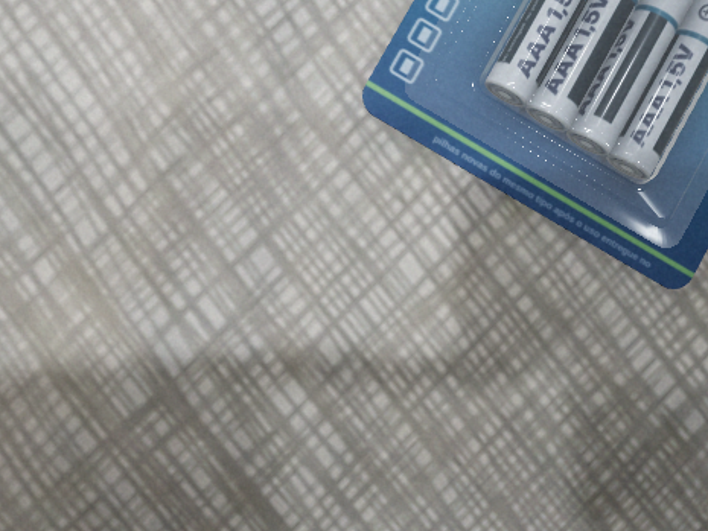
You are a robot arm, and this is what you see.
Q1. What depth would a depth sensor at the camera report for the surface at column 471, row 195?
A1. In this image, the depth of the surface at column 471, row 195 is roughly 218mm.

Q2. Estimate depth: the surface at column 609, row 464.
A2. The scene depth at the surface at column 609, row 464 is 221mm.

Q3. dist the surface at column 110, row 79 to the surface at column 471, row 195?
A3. Between the surface at column 110, row 79 and the surface at column 471, row 195, the distance is 81mm.

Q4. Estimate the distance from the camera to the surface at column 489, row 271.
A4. The distance from the camera to the surface at column 489, row 271 is 218mm.

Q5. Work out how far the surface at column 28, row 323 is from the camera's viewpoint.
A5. From the lens, the surface at column 28, row 323 is about 212mm away.

